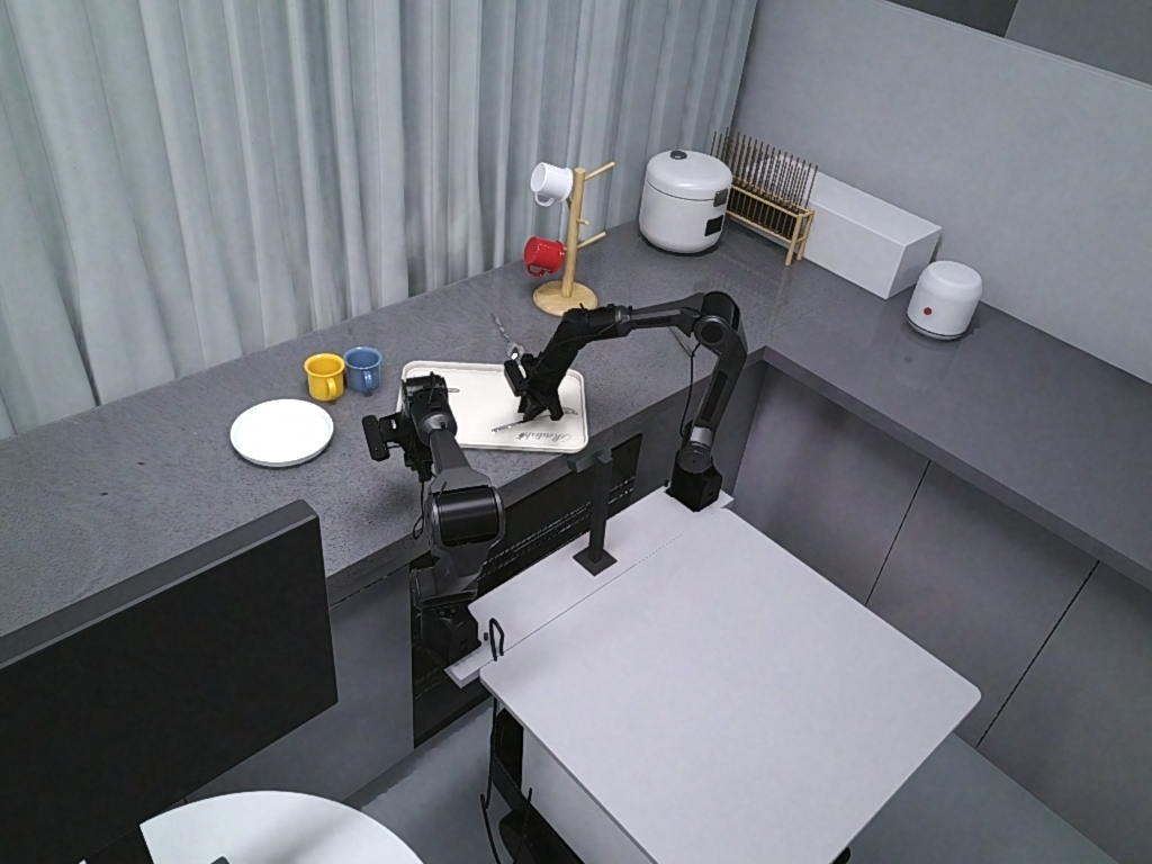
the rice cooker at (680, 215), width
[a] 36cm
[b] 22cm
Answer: b
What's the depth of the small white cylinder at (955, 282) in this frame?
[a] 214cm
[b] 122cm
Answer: a
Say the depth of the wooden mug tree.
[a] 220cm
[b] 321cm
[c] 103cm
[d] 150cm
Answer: a
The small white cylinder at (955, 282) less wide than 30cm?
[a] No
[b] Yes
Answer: b
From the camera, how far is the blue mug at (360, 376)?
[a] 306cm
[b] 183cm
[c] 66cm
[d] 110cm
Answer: b
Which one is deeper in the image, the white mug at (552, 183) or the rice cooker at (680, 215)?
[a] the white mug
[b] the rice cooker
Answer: b
